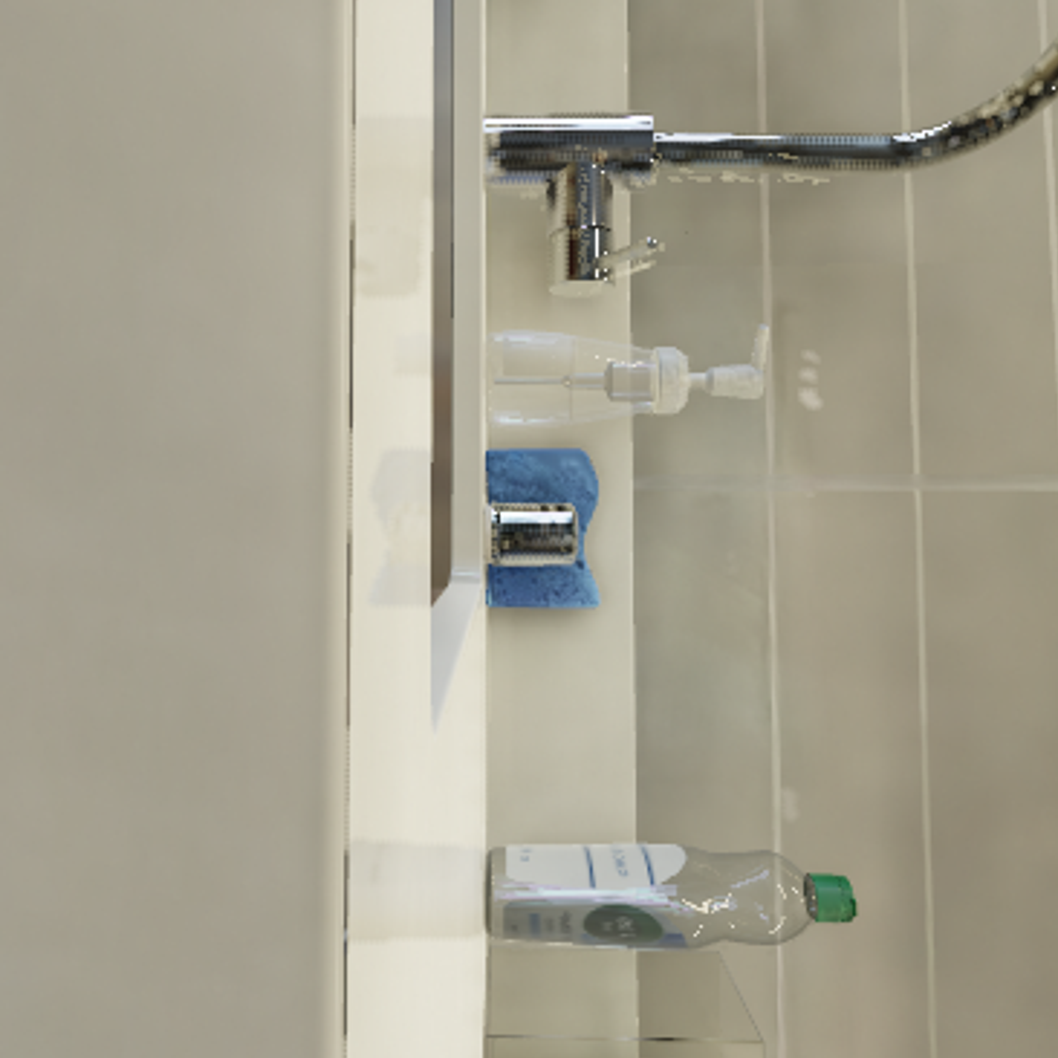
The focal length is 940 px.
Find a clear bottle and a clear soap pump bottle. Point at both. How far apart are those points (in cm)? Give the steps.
Clear bottle: pixel (559, 903), depth: about 55.5 cm
Clear soap pump bottle: pixel (530, 374), depth: about 59.9 cm
Offset across the image: about 31.7 cm
Depth offset = 59.9 - 55.5 = 4.4 cm
Total distance = sqrt(offset across the image^2 + depth offset^2) = sqrt(31.7^2 + 4.4^2) = 32.0 cm
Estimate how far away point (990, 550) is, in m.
0.67
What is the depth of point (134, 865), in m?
0.08
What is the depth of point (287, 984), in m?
0.08
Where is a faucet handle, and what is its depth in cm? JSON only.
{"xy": [576, 267], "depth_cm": 61.0}
